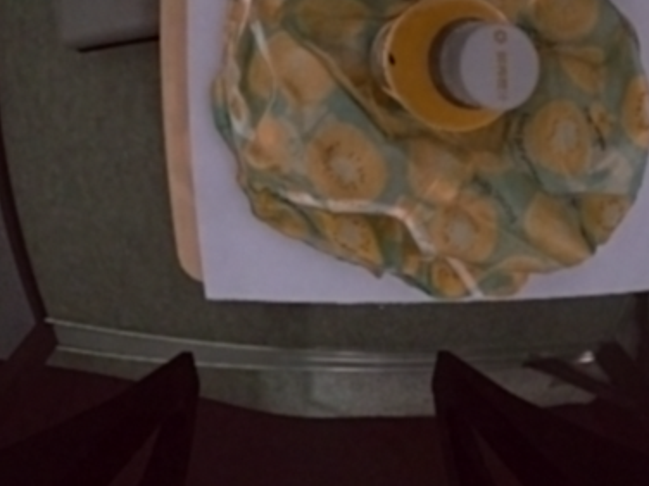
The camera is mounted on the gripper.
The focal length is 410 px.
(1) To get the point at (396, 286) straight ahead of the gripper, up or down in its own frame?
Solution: down
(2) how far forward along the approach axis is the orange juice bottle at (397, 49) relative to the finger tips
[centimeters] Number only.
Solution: 7.7
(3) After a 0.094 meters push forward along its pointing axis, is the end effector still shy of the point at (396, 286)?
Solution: Yes
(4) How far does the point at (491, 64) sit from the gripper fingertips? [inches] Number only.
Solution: 4.2
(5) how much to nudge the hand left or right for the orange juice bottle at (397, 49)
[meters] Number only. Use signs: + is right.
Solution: +0.033
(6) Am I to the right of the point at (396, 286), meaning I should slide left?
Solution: No
